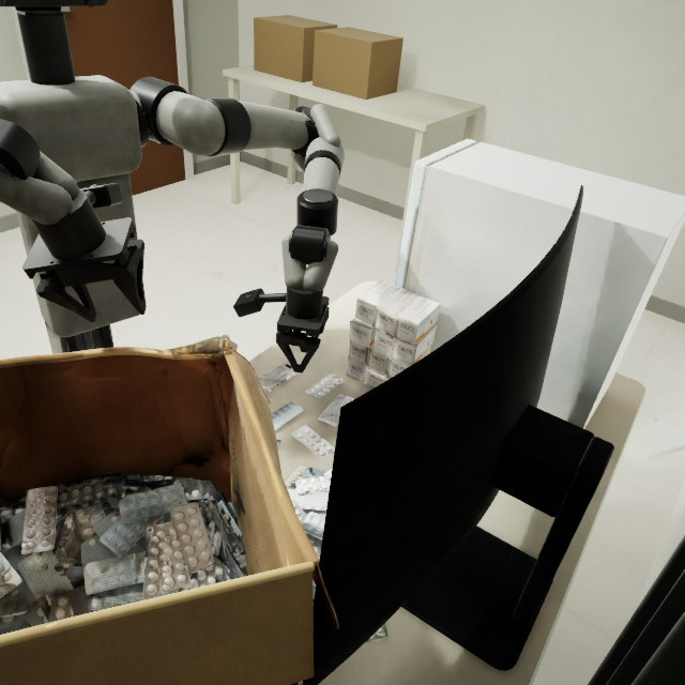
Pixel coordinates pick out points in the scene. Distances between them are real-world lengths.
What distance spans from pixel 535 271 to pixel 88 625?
490 mm

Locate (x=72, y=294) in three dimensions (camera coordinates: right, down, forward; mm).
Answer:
(-455, -80, 1006)

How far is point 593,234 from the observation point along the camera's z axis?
866 mm

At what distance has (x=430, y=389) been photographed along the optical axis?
1.547 ft

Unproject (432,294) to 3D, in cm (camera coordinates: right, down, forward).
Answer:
(16.3, -8.6, 107.8)

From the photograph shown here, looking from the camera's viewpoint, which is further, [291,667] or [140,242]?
[140,242]

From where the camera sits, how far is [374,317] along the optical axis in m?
1.050

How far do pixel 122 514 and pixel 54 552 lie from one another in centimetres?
8.0

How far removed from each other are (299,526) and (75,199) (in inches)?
14.79

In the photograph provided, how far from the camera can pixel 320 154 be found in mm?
1031

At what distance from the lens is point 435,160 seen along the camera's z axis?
1000 millimetres

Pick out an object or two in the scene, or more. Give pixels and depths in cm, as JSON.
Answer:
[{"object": "medicine carton", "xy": [369, 297], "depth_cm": 106.0}, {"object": "blister pack", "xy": [134, 507], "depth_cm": 71.3}, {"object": "black monitor", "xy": [413, 549], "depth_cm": 56.3}]

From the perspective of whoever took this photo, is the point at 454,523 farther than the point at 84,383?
No

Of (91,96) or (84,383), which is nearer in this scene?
(84,383)

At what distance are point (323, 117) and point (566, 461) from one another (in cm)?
76.2

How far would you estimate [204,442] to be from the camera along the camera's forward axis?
75.0 cm

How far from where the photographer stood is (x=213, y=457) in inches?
30.14

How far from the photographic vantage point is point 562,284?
69.7 centimetres
